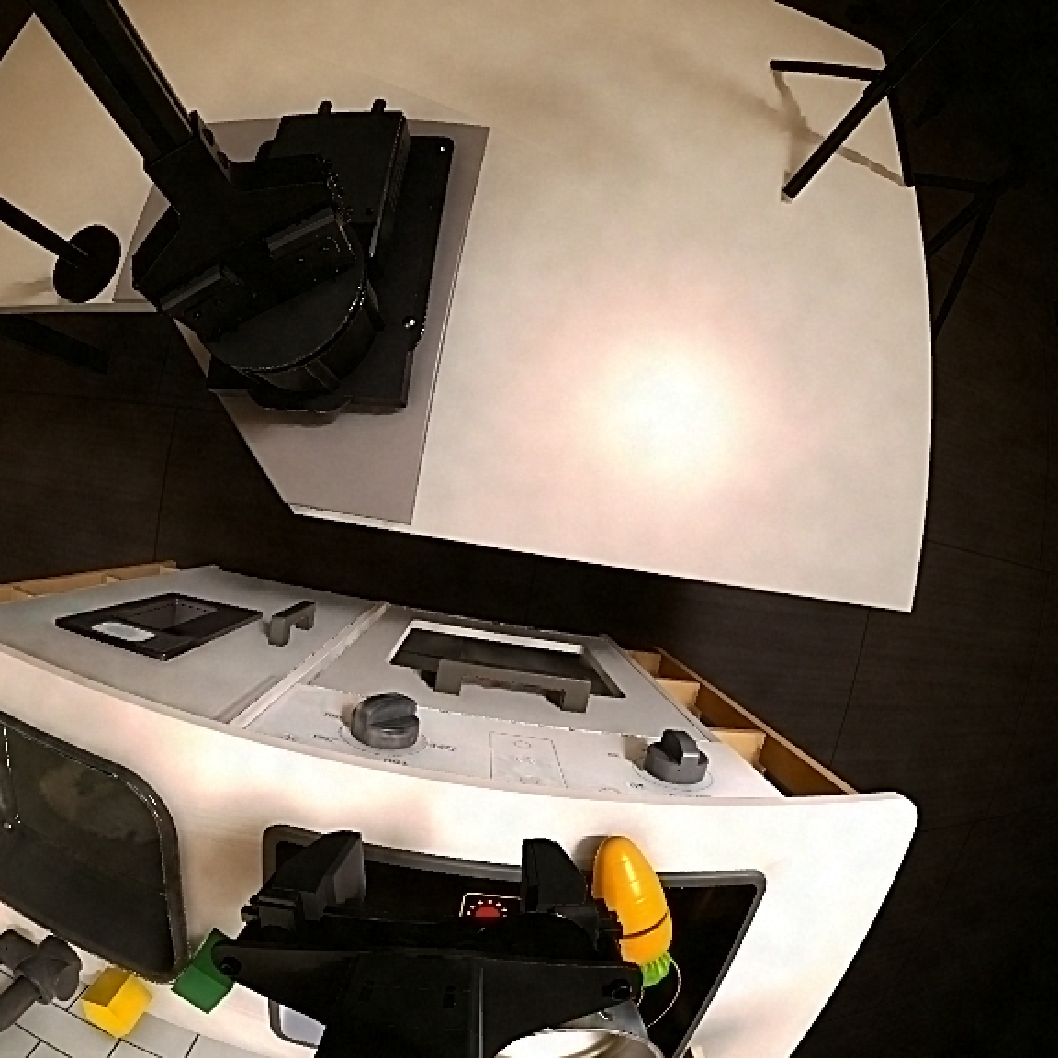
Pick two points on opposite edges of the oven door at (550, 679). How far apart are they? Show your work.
Real size ≈ 29.8 cm
Endpoints: (348, 648), (666, 698)
Apparent size = √((666 − 348)² + (698 − 648)²) = 322 px
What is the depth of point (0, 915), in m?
0.24
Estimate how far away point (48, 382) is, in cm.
78.2
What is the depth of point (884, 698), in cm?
81.3
